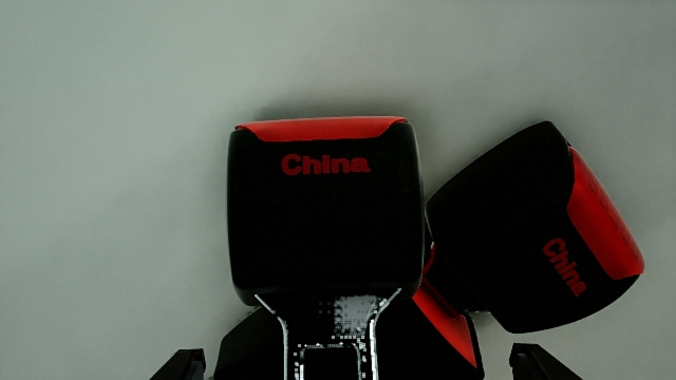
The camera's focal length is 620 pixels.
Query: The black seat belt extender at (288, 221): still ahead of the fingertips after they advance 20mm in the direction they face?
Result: Yes.
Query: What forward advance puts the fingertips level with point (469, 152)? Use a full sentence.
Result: Along the gripper's pointing direction, point (469, 152) lies ahead of the fingertips by 75mm.
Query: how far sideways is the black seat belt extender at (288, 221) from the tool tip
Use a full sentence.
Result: Centering the tool tip on the black seat belt extender at (288, 221) calls for a sideways translation of 17mm to the left.
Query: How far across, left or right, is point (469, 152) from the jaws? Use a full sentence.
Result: Measured left/right from the fingertips, point (469, 152) sits 34mm to the right.
